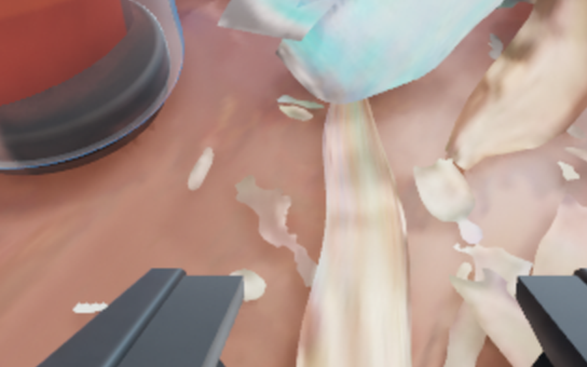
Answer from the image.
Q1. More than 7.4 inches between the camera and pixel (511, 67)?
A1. nope

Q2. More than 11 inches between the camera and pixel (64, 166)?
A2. nope

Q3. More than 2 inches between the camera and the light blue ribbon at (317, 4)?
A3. yep

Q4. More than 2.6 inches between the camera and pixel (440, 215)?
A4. yep

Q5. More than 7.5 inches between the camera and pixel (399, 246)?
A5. nope

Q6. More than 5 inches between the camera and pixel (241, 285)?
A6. nope

